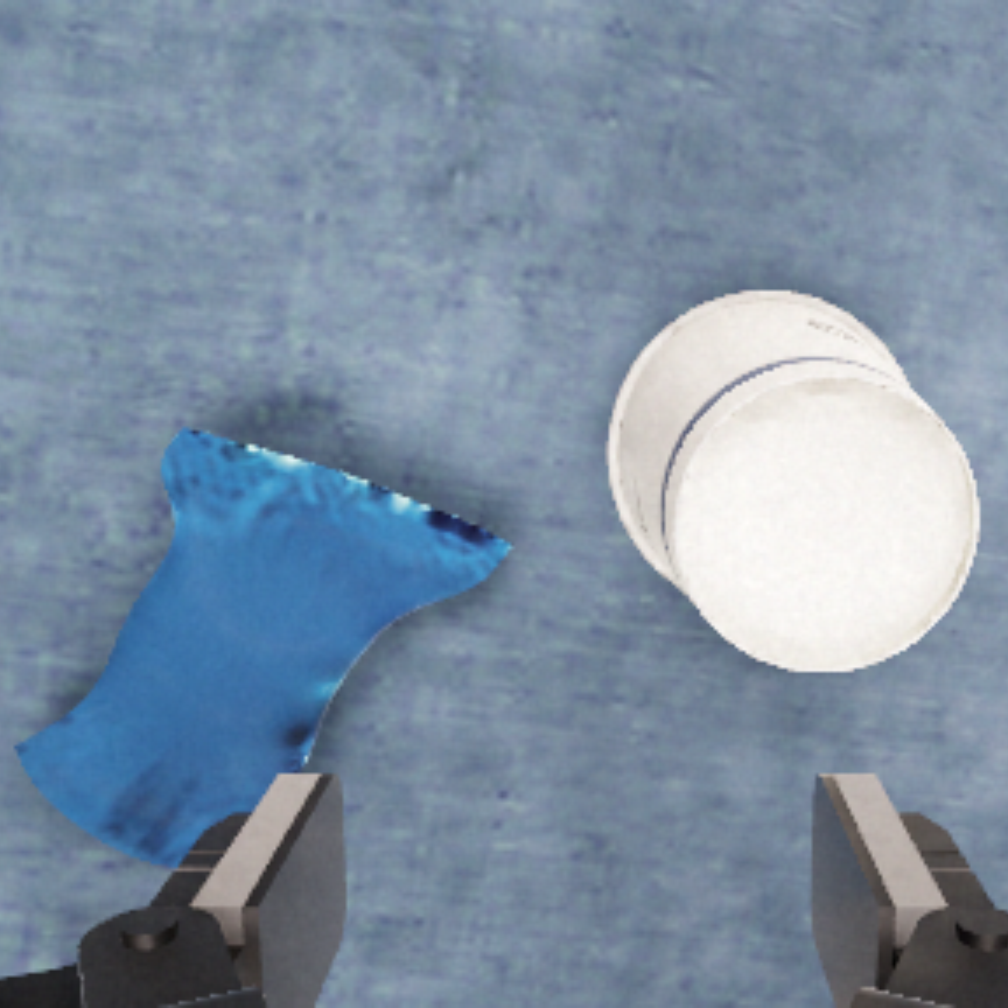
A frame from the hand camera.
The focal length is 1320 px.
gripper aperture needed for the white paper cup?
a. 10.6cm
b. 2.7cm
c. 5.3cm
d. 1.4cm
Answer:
c
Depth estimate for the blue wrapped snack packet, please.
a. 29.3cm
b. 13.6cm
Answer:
a
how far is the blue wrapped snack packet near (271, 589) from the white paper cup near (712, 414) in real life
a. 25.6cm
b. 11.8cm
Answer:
b
